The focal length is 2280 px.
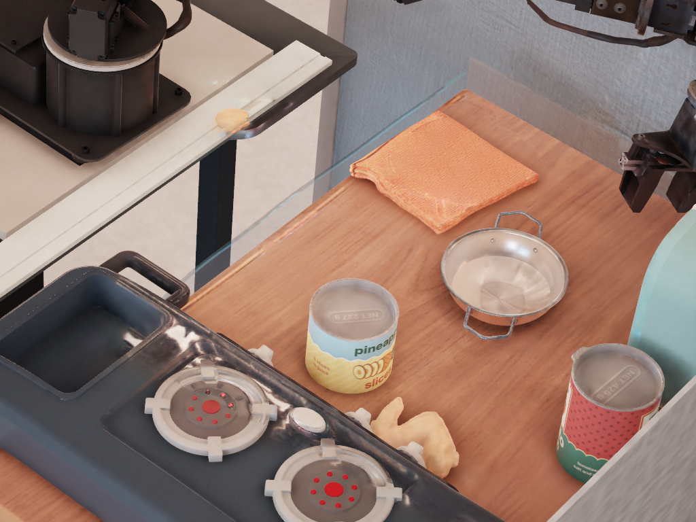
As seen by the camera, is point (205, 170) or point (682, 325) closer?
point (682, 325)

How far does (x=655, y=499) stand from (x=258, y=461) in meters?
0.27

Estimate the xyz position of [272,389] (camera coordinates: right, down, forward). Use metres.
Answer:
(-0.053, 0.091, 1.607)

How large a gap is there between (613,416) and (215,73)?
0.53 m

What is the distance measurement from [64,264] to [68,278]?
106.7 cm

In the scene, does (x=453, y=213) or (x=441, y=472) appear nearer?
(x=441, y=472)

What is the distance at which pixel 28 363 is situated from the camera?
5.397 feet

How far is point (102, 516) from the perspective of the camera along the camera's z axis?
1.56 meters

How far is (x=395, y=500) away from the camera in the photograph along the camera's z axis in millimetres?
1535

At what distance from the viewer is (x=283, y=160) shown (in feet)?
9.51

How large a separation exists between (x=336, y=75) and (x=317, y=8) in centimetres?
119.6

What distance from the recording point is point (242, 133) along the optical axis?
6.192 ft

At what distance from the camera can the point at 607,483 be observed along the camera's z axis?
4.506 ft

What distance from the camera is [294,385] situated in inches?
63.27

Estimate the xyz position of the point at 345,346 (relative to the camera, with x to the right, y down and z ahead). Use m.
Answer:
(-0.002, 0.062, 1.633)

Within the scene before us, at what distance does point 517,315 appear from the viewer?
1.70m

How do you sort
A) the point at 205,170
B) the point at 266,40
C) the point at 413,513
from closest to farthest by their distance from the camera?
the point at 413,513, the point at 266,40, the point at 205,170
